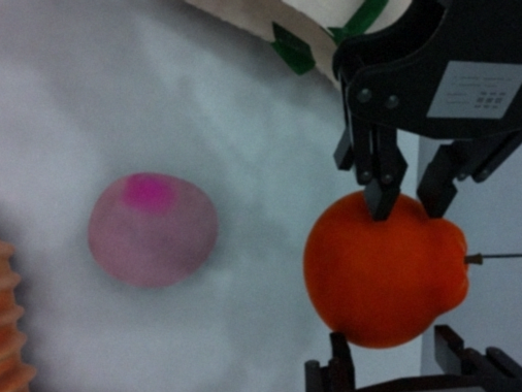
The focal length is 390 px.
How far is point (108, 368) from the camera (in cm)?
21.9
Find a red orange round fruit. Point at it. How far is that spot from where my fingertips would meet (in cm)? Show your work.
Where the fingertips would meet: pixel (390, 348), depth ≈ 18.9 cm
Red orange round fruit: pixel (398, 271), depth ≈ 17.3 cm
Forward = object depth - fingertip depth = 17.3 - 18.9 = -1.6 cm
Right of the fingertips ≈ 0.0 cm
Down from the fingertips ≈ -4.0 cm
Distance = sqrt(forward^2 + right^2 + down^2) = sqrt((-1.6)^2 + 0.0^2 + (-4.0)^2) = 4.3 cm
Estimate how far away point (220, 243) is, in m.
0.271
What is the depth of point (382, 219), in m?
0.176
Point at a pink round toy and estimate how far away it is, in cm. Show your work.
Position in the image: (143, 211)
Edge pixels: (141, 287), (164, 174)
Size in pixels = sqrt((164 - 141)^2 + (287 - 174)^2) = 115 px
Real size ≈ 5.9 cm
Distance = focal length * real size / size in pixels = 390 * 5.9 / 115 = 20.0 cm
